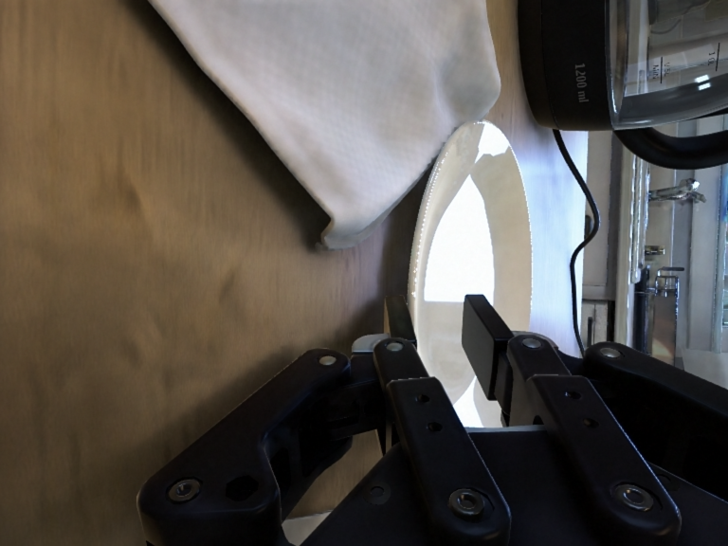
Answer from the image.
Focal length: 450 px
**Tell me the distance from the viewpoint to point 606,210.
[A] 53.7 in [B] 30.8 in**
[A] 53.7 in

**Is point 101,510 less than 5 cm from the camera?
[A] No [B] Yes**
[A] No

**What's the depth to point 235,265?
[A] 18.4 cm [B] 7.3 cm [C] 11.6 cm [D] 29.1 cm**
[C] 11.6 cm

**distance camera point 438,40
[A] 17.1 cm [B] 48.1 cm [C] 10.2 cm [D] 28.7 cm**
[A] 17.1 cm

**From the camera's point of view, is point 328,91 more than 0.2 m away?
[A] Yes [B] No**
[B] No

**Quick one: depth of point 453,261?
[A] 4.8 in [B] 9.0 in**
[B] 9.0 in

